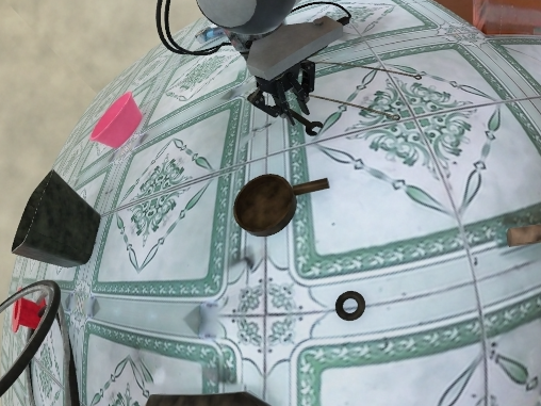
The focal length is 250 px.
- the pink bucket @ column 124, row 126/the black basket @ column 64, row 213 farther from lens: pink bucket
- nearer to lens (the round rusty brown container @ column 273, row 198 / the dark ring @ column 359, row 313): dark ring
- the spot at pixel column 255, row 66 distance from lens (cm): 27
